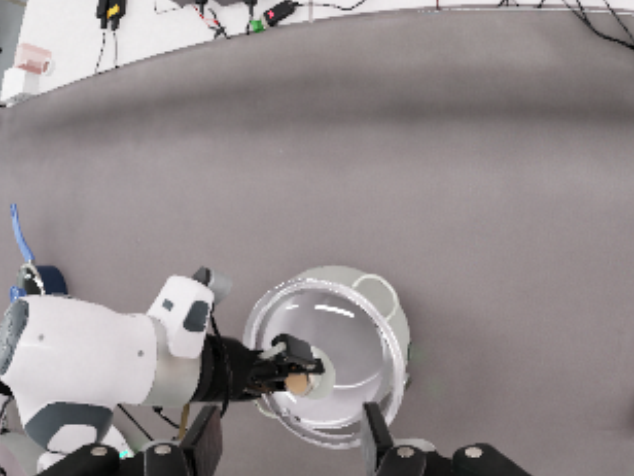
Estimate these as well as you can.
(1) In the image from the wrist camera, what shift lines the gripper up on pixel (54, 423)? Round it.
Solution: Left 21 cm and down 9 cm.
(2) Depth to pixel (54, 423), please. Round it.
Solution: Around 29 cm.
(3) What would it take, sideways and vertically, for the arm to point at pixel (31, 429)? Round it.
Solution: Left 25 cm and down 11 cm.
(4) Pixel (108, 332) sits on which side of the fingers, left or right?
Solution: Left.
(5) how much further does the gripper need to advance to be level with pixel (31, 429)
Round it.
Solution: Around 14 cm.
